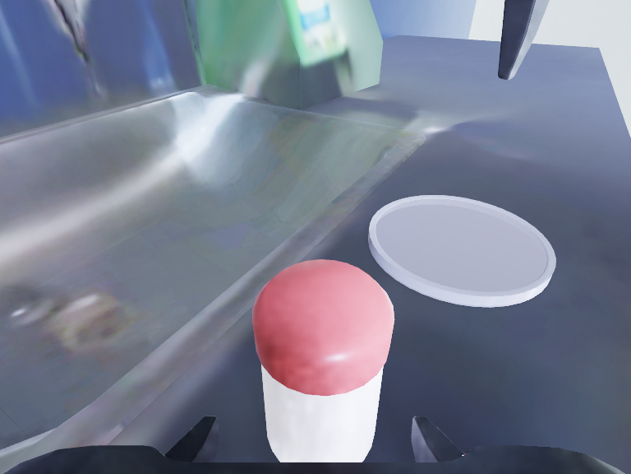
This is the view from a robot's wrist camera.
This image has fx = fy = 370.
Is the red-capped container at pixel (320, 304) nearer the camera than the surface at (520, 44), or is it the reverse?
The red-capped container at pixel (320, 304) is nearer the lens.
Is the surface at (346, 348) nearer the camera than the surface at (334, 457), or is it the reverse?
The surface at (346, 348) is nearer the lens.
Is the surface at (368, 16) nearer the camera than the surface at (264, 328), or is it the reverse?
The surface at (264, 328) is nearer the lens.
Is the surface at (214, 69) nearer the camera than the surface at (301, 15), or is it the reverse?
The surface at (301, 15) is nearer the lens.
